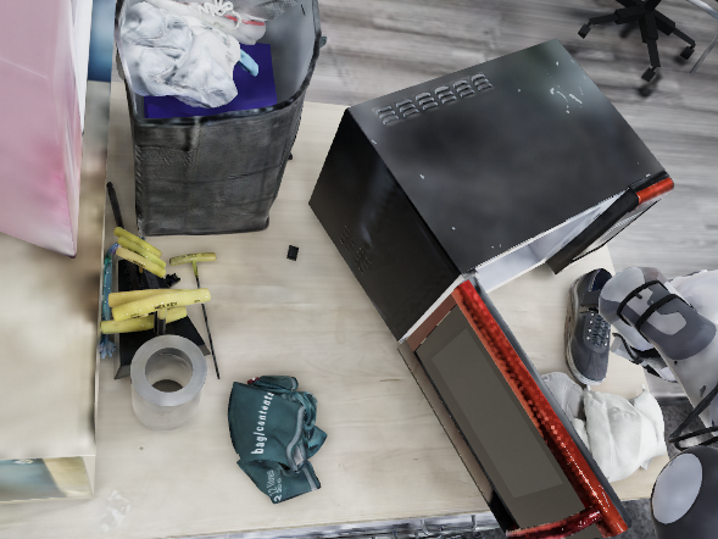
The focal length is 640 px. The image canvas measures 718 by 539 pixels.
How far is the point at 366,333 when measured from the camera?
45.06 inches

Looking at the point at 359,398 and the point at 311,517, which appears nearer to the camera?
the point at 311,517

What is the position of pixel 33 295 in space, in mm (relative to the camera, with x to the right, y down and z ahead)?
(-348, 28, 678)

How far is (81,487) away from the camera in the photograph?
81.5cm

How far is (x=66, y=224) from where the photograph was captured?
25.31 inches

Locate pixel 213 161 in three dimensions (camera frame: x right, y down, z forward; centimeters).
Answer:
(-21.5, -15.9, 95.6)

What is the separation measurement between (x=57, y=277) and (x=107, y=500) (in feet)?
1.275

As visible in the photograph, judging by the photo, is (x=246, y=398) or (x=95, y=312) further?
(x=246, y=398)

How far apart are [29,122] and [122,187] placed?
2.088 ft

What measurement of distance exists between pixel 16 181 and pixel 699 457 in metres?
0.667

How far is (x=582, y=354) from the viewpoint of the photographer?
121.1 cm

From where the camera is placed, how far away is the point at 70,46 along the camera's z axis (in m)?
0.589

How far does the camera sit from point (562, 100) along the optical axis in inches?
44.58

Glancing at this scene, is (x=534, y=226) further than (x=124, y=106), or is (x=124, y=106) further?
(x=124, y=106)

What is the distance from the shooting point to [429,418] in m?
1.108

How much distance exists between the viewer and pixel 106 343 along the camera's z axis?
0.991 metres

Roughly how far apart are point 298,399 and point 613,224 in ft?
2.041
